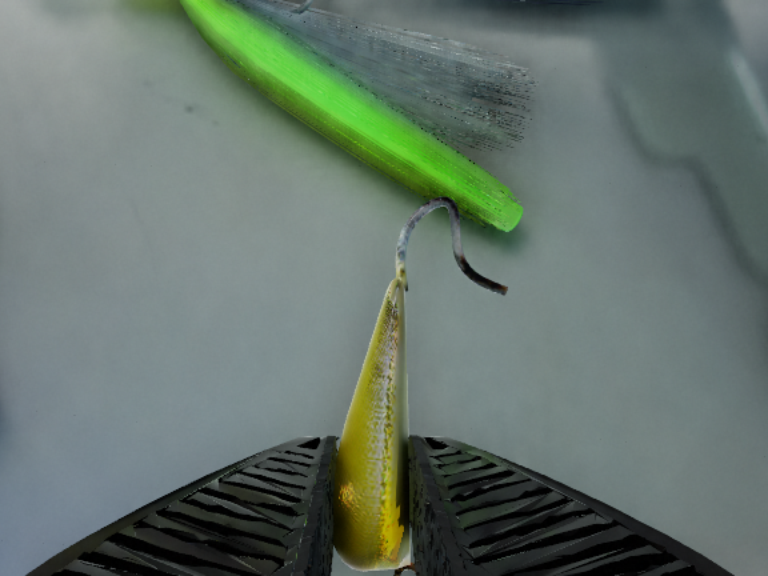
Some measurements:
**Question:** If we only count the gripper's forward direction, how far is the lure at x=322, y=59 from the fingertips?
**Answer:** Looks like 7.6 centimeters.

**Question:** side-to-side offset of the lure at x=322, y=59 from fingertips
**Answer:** Just about 1.0 centimeters left.

